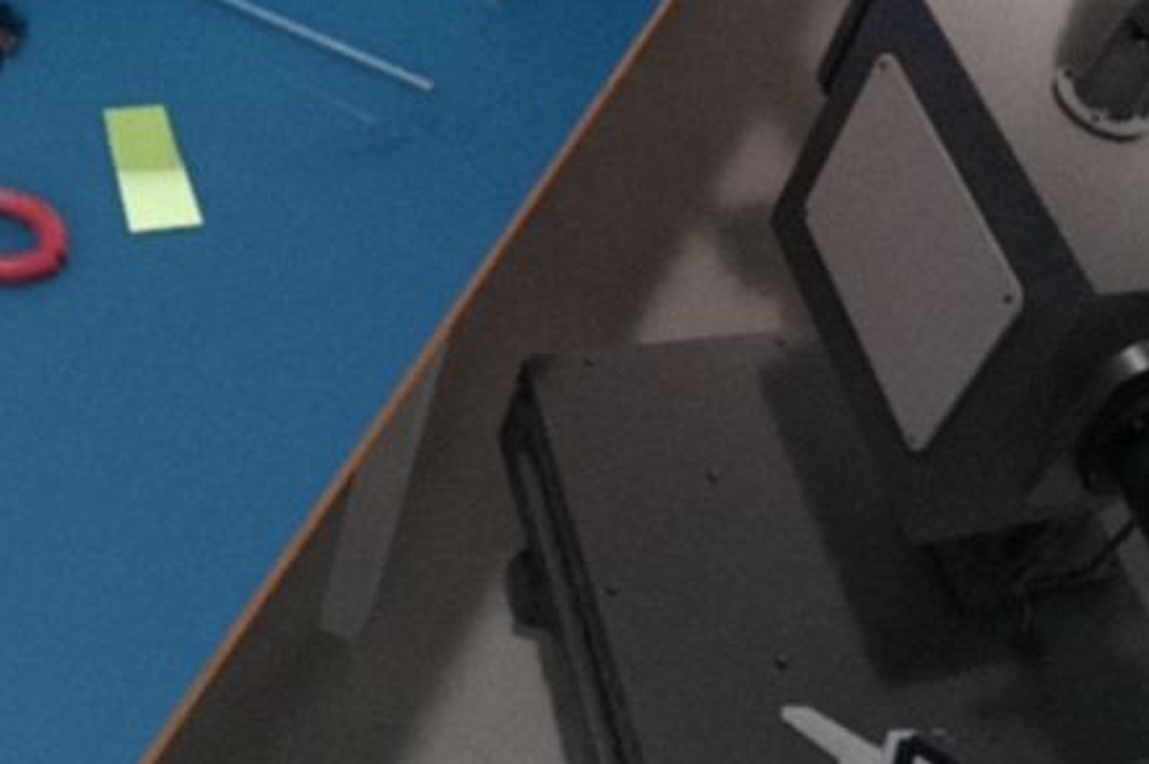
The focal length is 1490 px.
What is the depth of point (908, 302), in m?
1.014
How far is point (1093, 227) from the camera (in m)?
0.884
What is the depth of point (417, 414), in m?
1.296
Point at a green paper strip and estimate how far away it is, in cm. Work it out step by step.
Location: (149, 196)
Edge pixels: (117, 175), (181, 159)
Apparent size = √((181 − 117)² + (175 − 159)²) = 66 px
Physical size ≈ 4.1 cm
Depth = focal length × physical size ÷ apparent size = 1490 × 4.1 ÷ 66 = 92.6 cm
